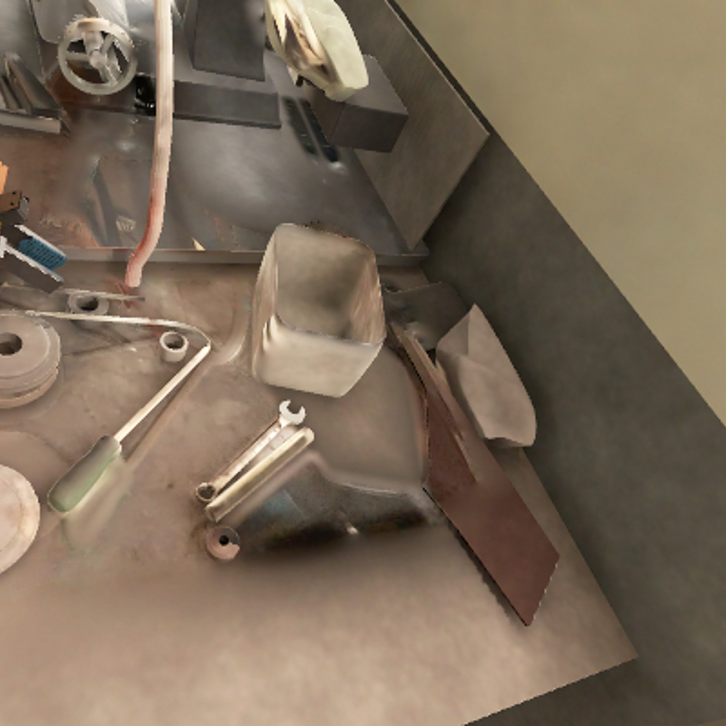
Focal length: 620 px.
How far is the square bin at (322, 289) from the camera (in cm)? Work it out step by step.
Real size ≈ 19.7 cm
Edges: (305, 391), (335, 234)
Size in pixels = √((335 − 305)² + (391 − 234)²) = 160 px
Distance = focal length × real size ÷ size in pixels = 620 × 19.7 ÷ 160 = 76.3 cm
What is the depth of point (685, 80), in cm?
58.8
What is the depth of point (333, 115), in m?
0.823
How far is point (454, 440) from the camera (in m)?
0.735
